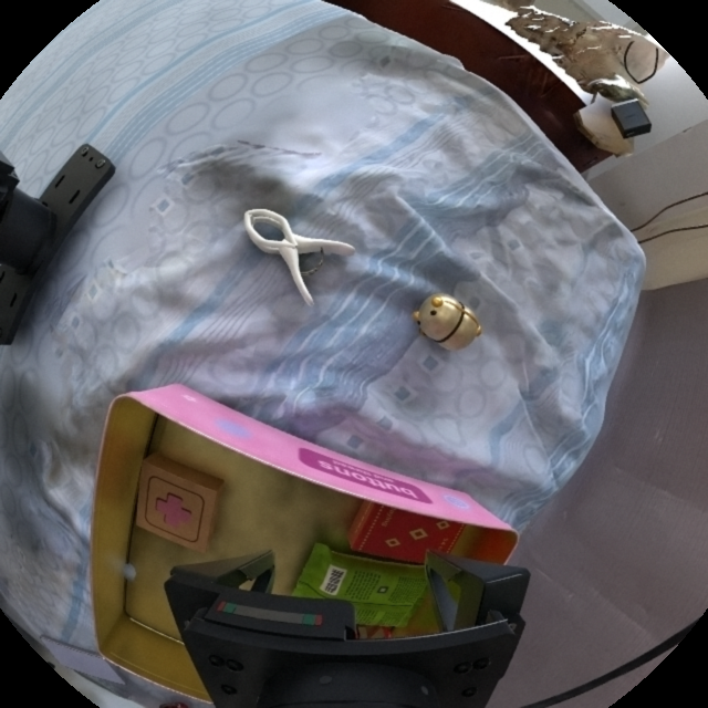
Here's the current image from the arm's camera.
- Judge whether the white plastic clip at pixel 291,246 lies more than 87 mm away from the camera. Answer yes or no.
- yes
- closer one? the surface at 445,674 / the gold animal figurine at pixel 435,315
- the surface at 445,674
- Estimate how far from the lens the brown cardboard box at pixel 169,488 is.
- Approximately 166 mm.
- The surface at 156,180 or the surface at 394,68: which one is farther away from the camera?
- The surface at 394,68, by depth.
